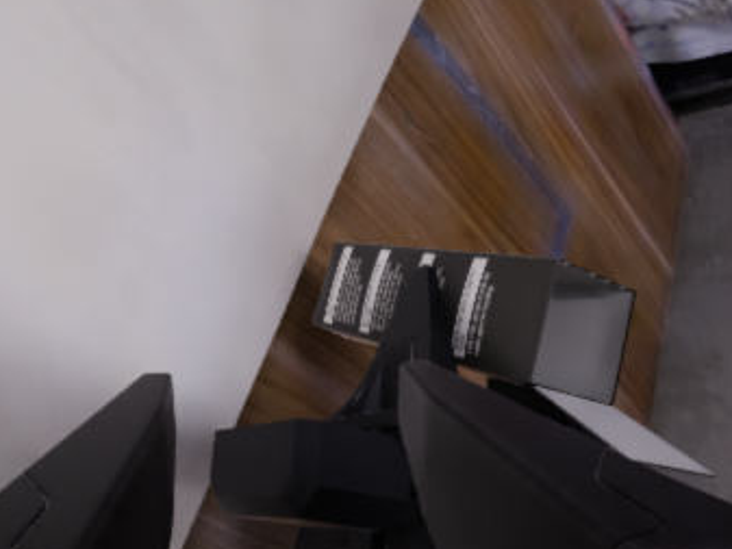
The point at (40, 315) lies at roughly 11.2 inches from the camera.
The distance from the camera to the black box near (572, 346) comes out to 11.9 inches.
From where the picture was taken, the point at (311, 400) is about 16.9 inches away.
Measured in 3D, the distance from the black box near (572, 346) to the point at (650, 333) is 21.7 inches.
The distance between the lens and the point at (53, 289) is 11.4 inches.
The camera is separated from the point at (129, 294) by 12.6 inches.
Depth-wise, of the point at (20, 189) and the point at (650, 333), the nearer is the point at (20, 189).
